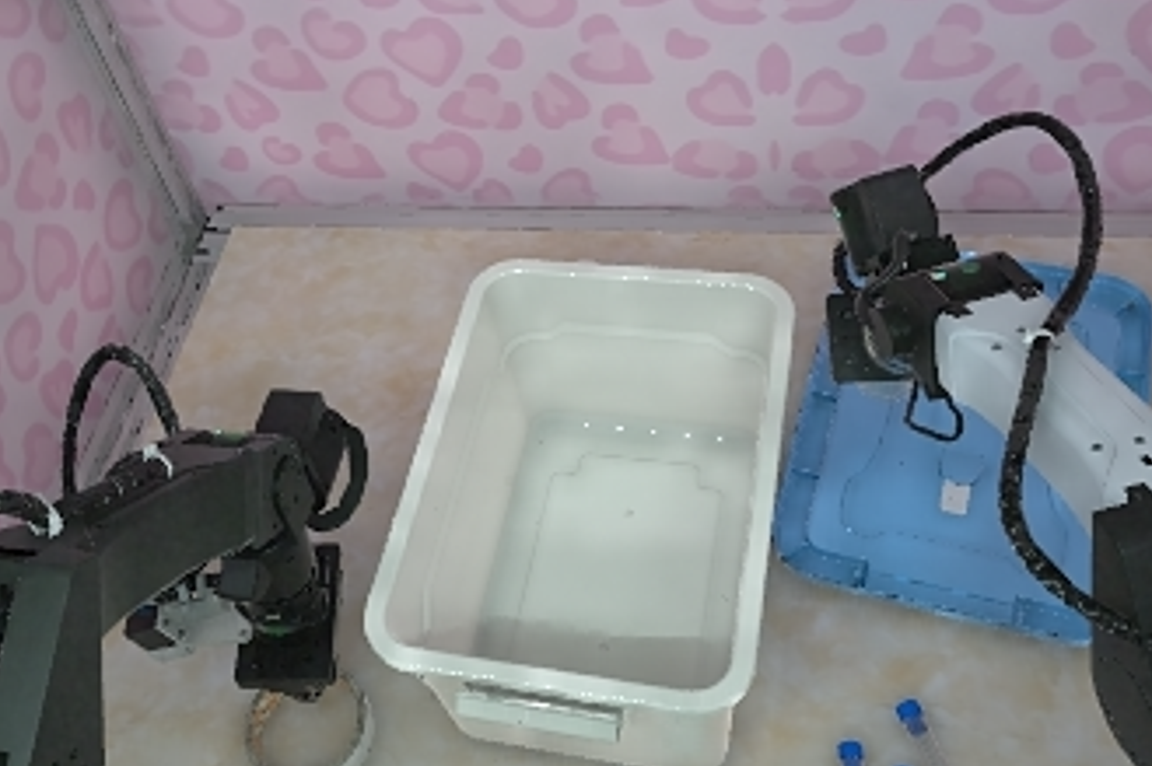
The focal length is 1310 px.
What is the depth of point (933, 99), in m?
1.099
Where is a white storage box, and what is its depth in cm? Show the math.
Location: (572, 561)
Edge pixels: (545, 748), (610, 262)
Apparent size = sqrt((610 - 545)^2 + (748 - 262)^2) = 490 px
Physical size ≈ 33.8 cm
Depth = focal length * physical size / apparent size = 1310 * 33.8 / 490 = 90.4 cm
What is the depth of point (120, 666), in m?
1.010
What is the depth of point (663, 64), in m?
1.126
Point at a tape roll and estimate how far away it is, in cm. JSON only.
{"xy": [253, 746], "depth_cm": 92.4}
